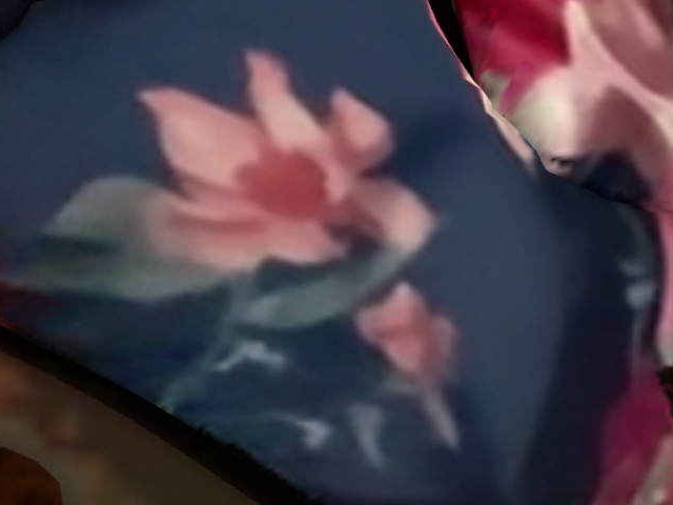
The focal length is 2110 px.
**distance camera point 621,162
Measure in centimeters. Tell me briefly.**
Measured from the camera, point 621,162 is 50.5 centimetres away.

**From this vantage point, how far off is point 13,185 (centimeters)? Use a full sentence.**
From the viewpoint of this photo, point 13,185 is 48.7 centimetres away.

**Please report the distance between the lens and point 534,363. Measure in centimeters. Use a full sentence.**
Seen from the camera, point 534,363 lies at a depth of 48.7 centimetres.

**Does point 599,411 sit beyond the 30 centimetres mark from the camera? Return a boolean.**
True

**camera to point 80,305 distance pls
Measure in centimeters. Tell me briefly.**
Point 80,305 is at a depth of 48.7 centimetres.

